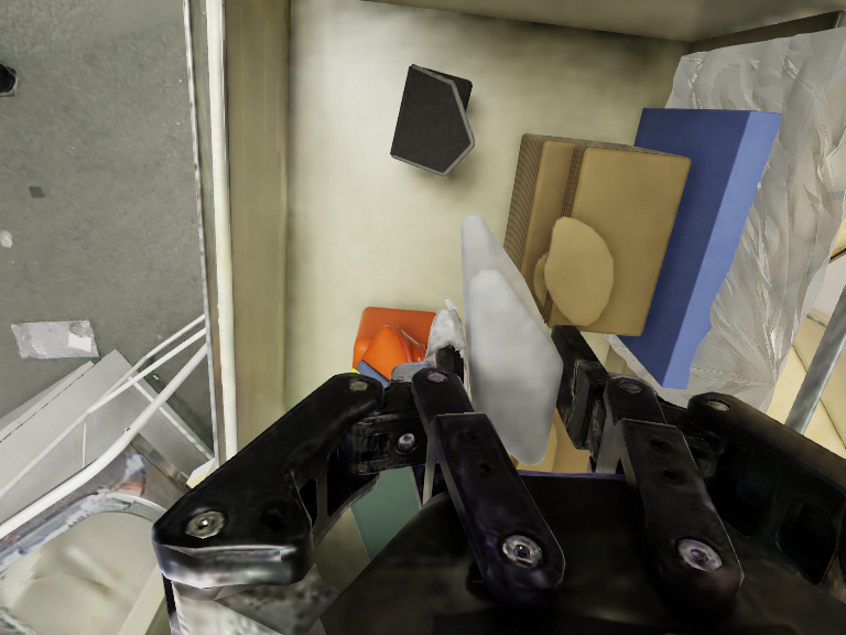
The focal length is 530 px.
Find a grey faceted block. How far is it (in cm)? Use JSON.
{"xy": [511, 350], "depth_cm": 14.3}
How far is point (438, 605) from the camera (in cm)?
7.3
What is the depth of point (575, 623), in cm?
7.1
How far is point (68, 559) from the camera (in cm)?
97.3
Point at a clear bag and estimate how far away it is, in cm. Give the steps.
Pixel: (60, 334)
Edge pixels: (16, 341), (95, 338)
Apparent span = sqrt((95 - 16)^2 + (341 - 338)^2) = 79 px
Real span ≈ 24.6 cm
Depth = focal length * real span / apparent span = 530 * 24.6 / 79 = 165.0 cm
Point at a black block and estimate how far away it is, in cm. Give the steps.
Pixel: (432, 94)
Edge pixels: (427, 170), (448, 73)
Apparent span = sqrt((448 - 427)^2 + (170 - 73)^2) = 99 px
Real span ≈ 6.8 cm
Depth = focal length * real span / apparent span = 530 * 6.8 / 99 = 36.4 cm
